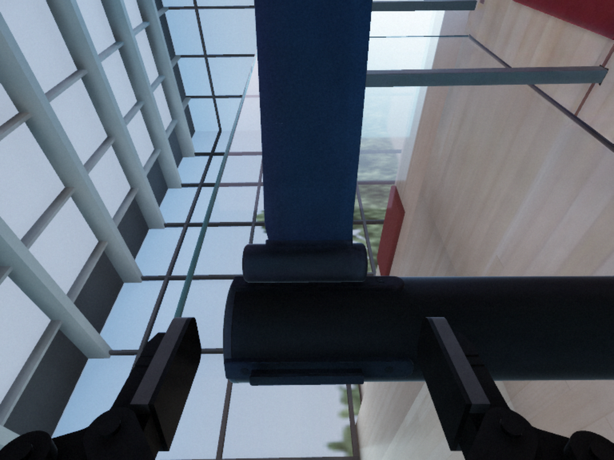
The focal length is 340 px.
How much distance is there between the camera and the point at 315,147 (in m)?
0.164

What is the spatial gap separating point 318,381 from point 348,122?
13.0cm

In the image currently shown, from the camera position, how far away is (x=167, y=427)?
4.00 inches

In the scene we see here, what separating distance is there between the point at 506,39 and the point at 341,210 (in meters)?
1.685

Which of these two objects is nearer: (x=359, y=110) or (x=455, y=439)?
(x=455, y=439)

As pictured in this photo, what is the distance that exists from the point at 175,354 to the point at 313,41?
0.133 meters

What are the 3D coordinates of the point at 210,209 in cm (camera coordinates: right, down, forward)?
(-21.5, -4.6, 75.8)

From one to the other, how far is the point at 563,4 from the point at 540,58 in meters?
0.166

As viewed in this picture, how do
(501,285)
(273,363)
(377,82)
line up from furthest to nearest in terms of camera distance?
(377,82) > (501,285) > (273,363)

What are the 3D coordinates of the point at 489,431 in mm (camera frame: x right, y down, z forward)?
(46, 50, 85)

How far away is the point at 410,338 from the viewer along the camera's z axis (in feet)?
0.591

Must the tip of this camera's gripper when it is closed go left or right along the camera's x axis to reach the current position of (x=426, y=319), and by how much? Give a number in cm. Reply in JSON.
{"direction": "right", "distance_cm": 4.3}

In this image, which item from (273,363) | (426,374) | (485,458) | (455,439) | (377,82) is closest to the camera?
(485,458)

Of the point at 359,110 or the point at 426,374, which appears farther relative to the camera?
the point at 359,110

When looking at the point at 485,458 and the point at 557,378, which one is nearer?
the point at 485,458

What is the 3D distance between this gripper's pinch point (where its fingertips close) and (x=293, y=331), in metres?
0.047

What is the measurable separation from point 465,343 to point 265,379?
0.332 feet

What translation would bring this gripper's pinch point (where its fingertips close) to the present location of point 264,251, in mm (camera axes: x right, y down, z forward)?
(-24, -25, 49)

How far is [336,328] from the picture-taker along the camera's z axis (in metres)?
0.180

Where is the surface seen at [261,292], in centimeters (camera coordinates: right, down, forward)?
(-2.5, 3.5, 19.2)

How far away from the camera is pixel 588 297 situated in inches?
7.51

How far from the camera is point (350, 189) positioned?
0.174 metres

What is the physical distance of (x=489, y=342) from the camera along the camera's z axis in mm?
181

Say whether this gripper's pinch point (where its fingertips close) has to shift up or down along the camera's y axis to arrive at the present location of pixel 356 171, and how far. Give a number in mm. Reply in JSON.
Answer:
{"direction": "up", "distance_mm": 67}

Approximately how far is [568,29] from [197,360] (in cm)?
147.8

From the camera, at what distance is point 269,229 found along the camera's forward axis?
184 mm

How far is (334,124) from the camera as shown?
0.159 metres
